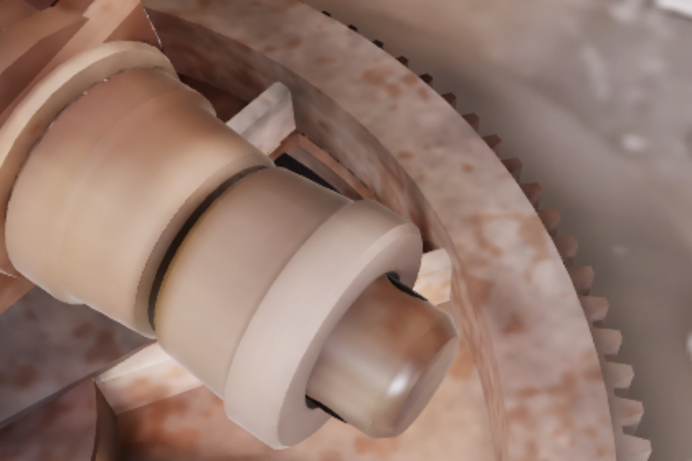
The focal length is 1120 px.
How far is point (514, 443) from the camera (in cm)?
22.3
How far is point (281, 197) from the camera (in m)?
0.14
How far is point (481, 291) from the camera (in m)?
0.24
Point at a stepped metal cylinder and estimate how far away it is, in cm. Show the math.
Pixel: (223, 304)
Opposite edges: (215, 394), (341, 195)
Size in pixels = sqrt((341 - 215)**2 + (394 - 195)**2) = 236 px
Physical size ~ 3.0 cm
Distance from the camera = focal length * physical size / size in pixels = 1120 * 3.0 / 236 = 14.2 cm
